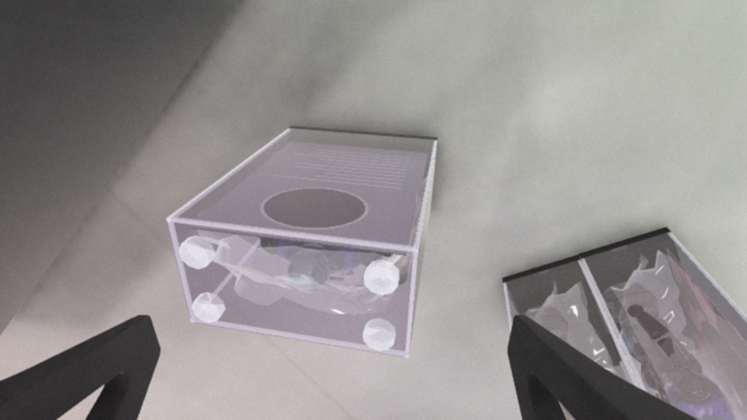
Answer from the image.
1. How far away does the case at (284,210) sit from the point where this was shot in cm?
14.2 cm
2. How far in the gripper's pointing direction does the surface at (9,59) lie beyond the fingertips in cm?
1.6 cm
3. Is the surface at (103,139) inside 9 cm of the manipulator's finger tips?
no
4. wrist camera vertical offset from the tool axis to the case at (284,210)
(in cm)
up: 1.7 cm
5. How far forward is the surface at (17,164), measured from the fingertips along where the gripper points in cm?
4.2 cm
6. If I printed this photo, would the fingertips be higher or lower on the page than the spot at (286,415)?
higher
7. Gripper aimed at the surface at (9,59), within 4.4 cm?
no
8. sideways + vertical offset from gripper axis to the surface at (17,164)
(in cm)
left: 10.8 cm / up: 3.4 cm
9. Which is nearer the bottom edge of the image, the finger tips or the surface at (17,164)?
the finger tips
